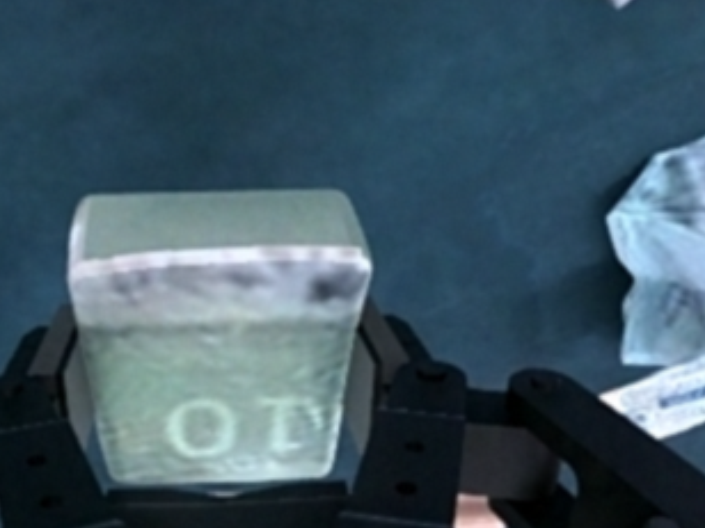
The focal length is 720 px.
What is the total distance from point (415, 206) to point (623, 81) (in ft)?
0.286

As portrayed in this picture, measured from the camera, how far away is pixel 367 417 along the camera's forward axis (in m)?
0.129

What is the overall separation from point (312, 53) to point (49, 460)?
156 mm

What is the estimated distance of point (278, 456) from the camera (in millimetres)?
162

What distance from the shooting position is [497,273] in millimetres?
289

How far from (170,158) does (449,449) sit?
0.531ft

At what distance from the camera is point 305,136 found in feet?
0.743

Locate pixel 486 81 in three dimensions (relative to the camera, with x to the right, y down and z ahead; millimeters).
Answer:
(44, -58, 225)

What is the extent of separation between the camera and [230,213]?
0.129 metres

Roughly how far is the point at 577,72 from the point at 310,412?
0.489 ft

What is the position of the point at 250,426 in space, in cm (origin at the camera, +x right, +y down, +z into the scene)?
(-2.1, 3.5, 15.3)

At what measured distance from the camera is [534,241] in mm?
280

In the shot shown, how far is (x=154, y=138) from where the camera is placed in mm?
216

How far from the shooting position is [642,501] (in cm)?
8.6

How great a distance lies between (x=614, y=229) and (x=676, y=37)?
7.6cm

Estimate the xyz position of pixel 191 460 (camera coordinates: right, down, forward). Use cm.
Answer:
(-3.6, 4.6, 15.8)

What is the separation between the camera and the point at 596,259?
0.295m
